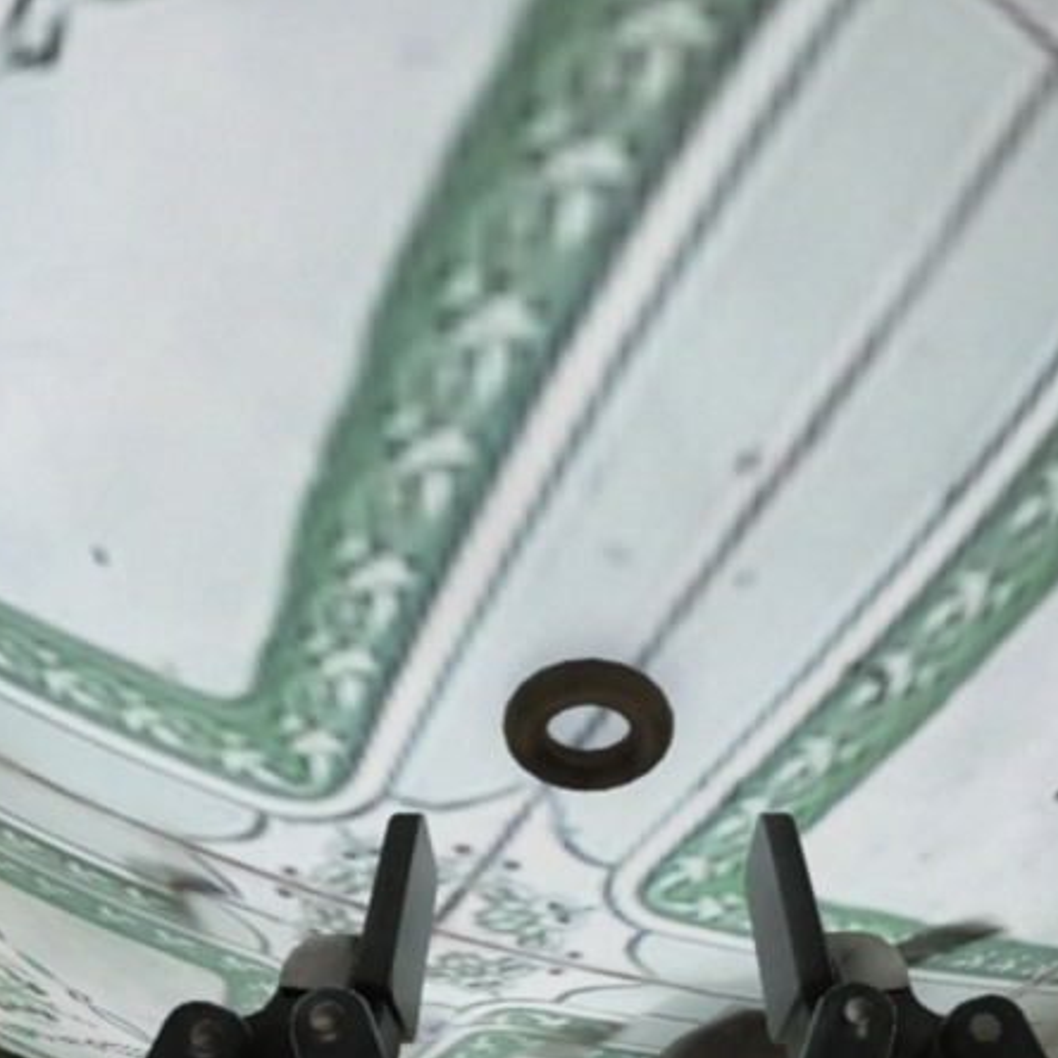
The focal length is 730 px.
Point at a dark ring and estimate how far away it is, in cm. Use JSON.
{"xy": [568, 768], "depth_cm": 17.4}
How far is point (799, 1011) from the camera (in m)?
0.097
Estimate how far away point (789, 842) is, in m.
0.118
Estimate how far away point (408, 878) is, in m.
0.112
